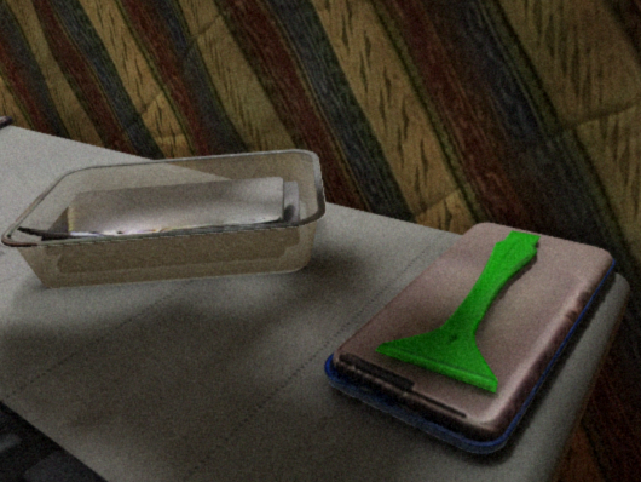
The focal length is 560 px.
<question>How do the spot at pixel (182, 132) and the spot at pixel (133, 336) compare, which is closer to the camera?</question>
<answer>The spot at pixel (133, 336).</answer>
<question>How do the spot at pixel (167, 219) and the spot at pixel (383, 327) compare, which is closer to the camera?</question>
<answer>The spot at pixel (383, 327).</answer>
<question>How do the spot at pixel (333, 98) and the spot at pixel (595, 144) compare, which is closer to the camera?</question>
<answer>The spot at pixel (595, 144).</answer>
